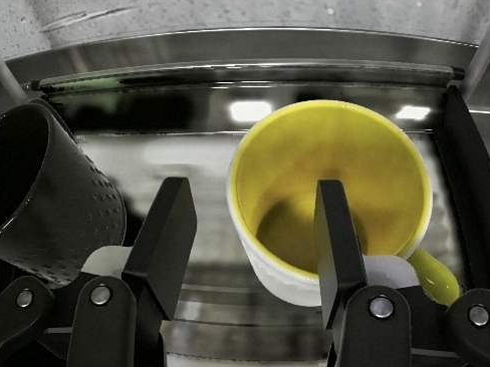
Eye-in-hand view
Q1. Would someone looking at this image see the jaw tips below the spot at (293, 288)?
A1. No.

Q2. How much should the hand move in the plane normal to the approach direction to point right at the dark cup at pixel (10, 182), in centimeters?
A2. Aligning the claw with the dark cup at pixel (10, 182) in the gripper's own frame takes 19.8 centimeters to the left and 4.4 centimeters down.

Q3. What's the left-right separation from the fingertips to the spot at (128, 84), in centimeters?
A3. Roughly 12.9 centimeters to the left for the spot at (128, 84).

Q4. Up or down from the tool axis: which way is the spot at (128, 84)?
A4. In the end effector's frame, the vertical direction toward the spot at (128, 84) is down.

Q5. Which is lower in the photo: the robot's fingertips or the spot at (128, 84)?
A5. The robot's fingertips are lower in the photo.

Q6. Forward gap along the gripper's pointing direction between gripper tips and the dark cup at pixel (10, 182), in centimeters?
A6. About 5.3 centimeters.

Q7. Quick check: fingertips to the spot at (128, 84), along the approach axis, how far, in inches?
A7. About 6.5 inches along the axis.

